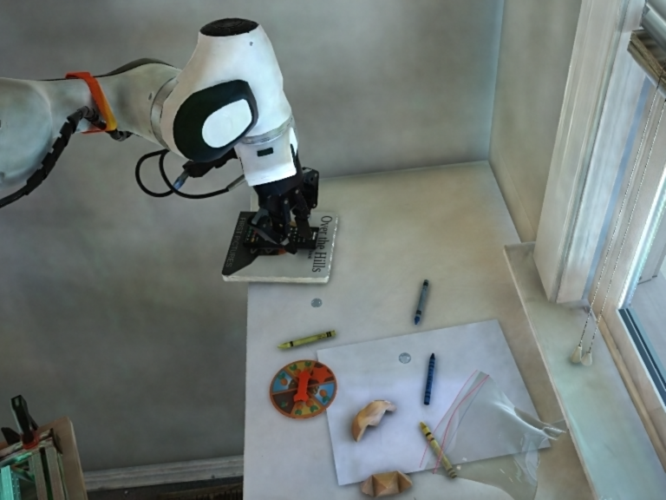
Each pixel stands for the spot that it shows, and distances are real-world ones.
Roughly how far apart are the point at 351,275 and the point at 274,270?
0.13 metres

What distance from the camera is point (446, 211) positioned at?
1.19 metres

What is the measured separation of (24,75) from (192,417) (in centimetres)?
108.4

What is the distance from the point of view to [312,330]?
102.6cm

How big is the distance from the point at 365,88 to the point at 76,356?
994mm

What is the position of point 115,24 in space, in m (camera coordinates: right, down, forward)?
(-0.344, -0.356, 1.043)

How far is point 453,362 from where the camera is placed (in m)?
0.96

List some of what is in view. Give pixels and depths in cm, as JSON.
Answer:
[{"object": "blind pull cord", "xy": [574, 358], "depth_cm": 84.8}, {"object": "clear plastic bag", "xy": [476, 432], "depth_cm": 81.8}, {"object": "round spinner", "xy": [309, 388], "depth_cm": 94.7}]

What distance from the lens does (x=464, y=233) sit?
1.15 metres

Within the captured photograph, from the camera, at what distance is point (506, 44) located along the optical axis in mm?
1078

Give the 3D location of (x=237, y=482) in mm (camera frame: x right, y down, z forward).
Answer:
(-292, 707, 2011)

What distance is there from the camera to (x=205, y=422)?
6.157 ft

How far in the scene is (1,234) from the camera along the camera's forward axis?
1332mm

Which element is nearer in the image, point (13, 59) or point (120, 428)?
point (13, 59)

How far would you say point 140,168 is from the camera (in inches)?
48.90

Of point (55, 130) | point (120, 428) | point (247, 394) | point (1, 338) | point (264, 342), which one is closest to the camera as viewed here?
point (55, 130)

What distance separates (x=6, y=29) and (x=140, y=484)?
4.766 ft

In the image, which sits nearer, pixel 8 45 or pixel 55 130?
pixel 55 130
